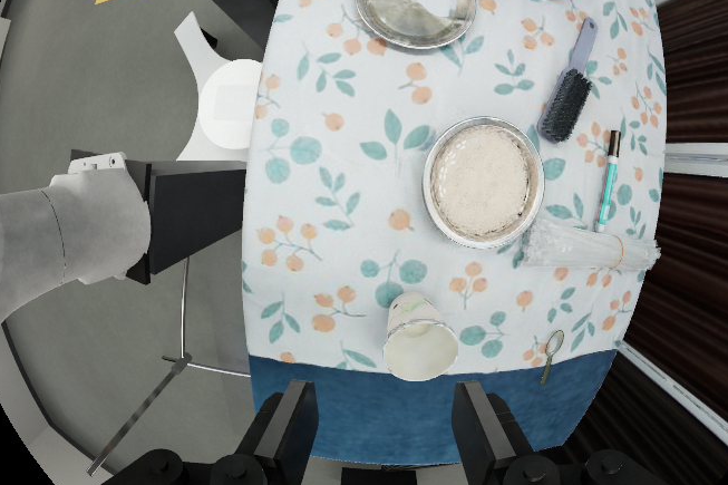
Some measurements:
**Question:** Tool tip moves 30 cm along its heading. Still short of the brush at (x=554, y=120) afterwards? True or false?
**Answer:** False

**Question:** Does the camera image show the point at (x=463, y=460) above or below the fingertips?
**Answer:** Below

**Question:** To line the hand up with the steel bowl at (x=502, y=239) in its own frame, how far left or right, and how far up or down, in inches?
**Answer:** 4.8 in to the right; 0.8 in up

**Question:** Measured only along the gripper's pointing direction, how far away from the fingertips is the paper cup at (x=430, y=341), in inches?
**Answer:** Around 8.7 in

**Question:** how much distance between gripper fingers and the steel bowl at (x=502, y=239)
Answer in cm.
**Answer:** Around 24.6 cm

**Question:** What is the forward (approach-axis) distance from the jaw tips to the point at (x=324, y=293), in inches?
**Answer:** Around 9.8 in

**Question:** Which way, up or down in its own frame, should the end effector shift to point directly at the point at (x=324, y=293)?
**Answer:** Down

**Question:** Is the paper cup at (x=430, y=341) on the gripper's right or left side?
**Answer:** Right

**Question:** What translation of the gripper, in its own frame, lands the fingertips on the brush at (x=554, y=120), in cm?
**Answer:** 18.8 cm to the right; 14.8 cm up; 21.5 cm forward

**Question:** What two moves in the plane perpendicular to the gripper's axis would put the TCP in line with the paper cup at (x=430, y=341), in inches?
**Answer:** 2.0 in to the right; 3.9 in down

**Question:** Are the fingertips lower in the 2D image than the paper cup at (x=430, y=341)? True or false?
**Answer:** True

